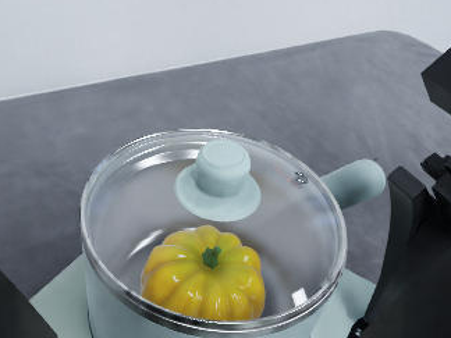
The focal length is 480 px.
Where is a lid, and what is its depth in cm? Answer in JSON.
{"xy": [187, 245], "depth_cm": 24.6}
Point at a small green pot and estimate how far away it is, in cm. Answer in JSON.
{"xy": [119, 327], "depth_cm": 25.6}
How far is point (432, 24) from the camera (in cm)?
102.7
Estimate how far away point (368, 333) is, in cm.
6.2
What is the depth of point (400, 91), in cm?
74.1
